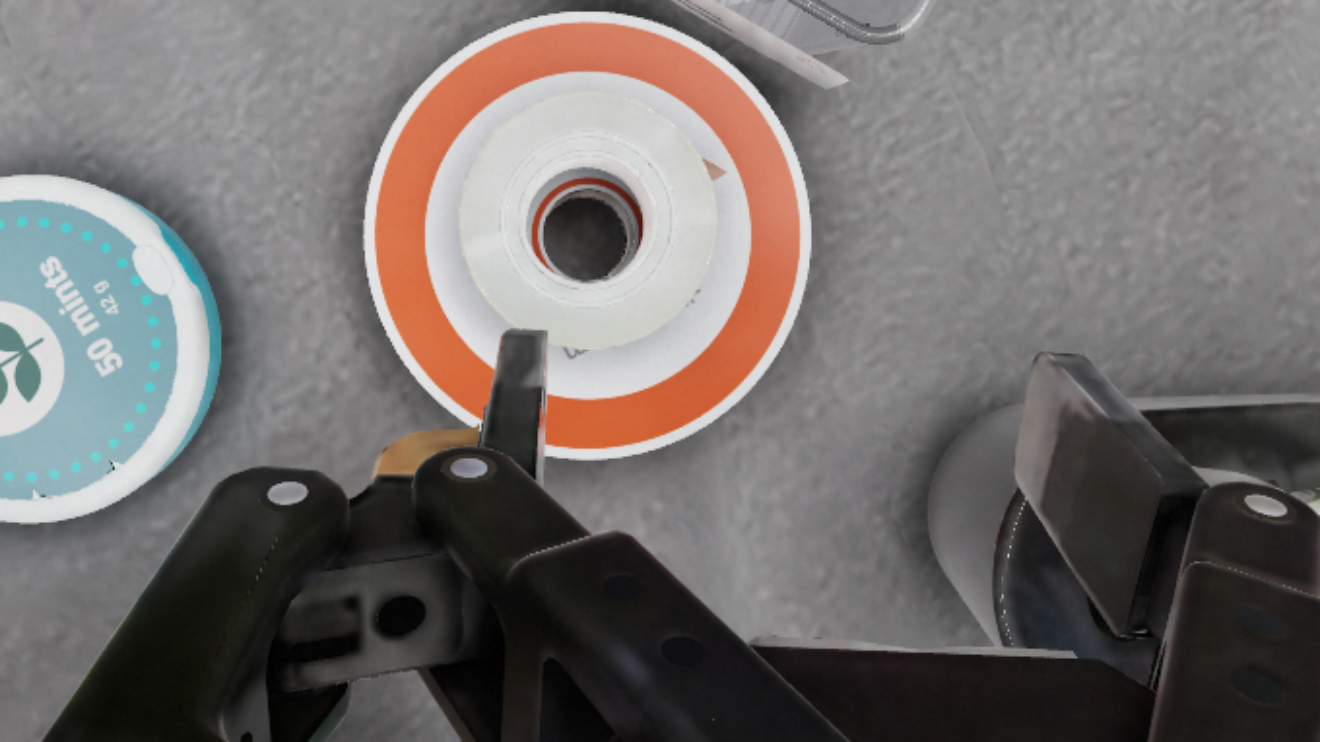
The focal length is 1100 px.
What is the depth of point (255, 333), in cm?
26.7
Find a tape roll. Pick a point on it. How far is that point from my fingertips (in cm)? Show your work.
Where the fingertips would meet: at (778, 376), depth ≈ 17.2 cm
Tape roll: at (546, 152), depth ≈ 22.6 cm
Forward = object depth - fingertip depth = 22.6 - 17.2 = 5.4 cm
Right of the fingertips ≈ -3.8 cm
Down from the fingertips ≈ -4.1 cm
Straight-line distance = sqrt(forward^2 + right^2 + down^2) = sqrt(5.4^2 + (-3.8)^2 + (-4.1)^2) = 7.8 cm
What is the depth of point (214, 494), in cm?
11.1
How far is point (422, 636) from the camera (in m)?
0.117
